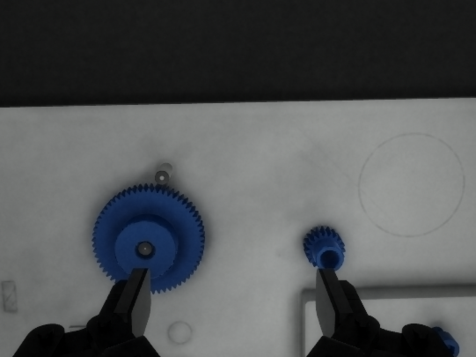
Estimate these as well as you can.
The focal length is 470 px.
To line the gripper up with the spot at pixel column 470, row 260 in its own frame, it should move 14.1 centimetres to the right and 2.0 centimetres down.
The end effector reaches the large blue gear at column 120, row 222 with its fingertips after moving 6.3 centimetres to the left, 0.9 centimetres up and 5.2 centimetres forward.
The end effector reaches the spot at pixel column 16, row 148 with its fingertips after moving 12.2 centimetres to the left, 4.9 centimetres up and 6.1 centimetres forward.
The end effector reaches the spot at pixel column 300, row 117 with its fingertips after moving 3.8 centimetres to the right, 6.5 centimetres up and 6.5 centimetres forward.
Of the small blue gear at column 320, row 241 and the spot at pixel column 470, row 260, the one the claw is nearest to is the small blue gear at column 320, row 241.
